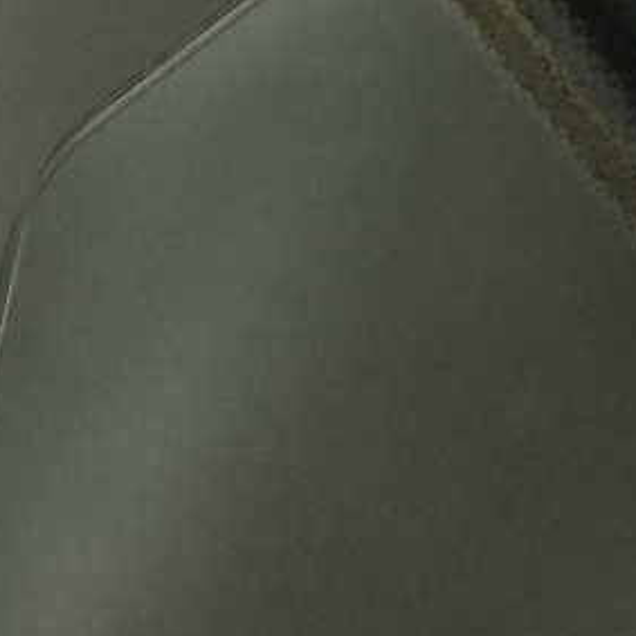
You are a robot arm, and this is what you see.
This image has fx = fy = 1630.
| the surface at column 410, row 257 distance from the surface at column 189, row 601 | 5 cm |
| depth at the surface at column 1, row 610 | 23 cm |
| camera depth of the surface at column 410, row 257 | 22 cm |
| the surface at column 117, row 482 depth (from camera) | 23 cm |
